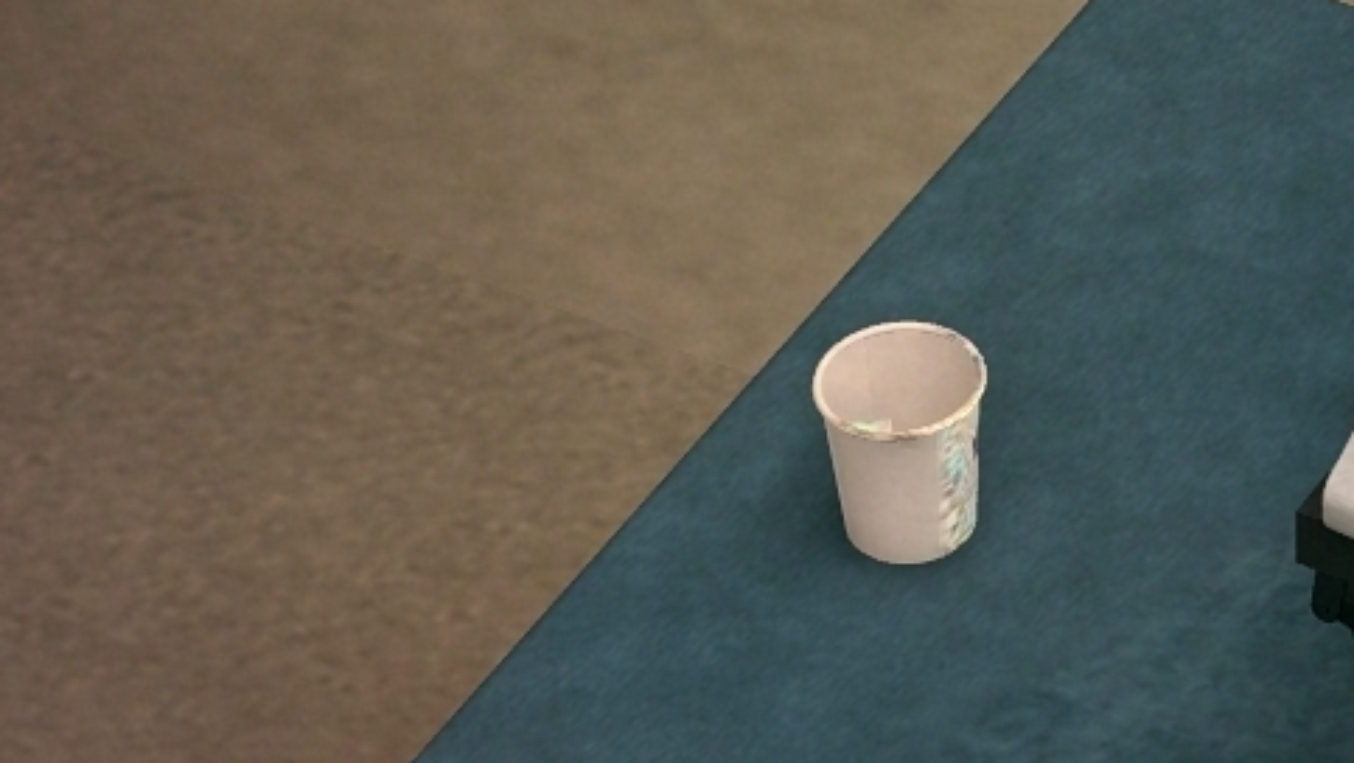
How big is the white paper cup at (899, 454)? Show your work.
Actual size ≈ 9.7 cm
Endpoints: (899, 323), (899, 563)
Size in the image = 563 − 323 = 240 px
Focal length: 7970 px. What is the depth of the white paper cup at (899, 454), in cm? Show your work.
Depth = focal length × actual size / size in the image = 7970 × 9.7 / 240 = 322.1 cm
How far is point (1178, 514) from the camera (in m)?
3.25
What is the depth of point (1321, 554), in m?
2.91
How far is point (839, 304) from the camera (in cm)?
336.2
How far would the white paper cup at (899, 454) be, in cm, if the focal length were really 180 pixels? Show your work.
Depth = focal length × actual size / size in the image = 180 × 9.7 / 240 = 7.3 cm
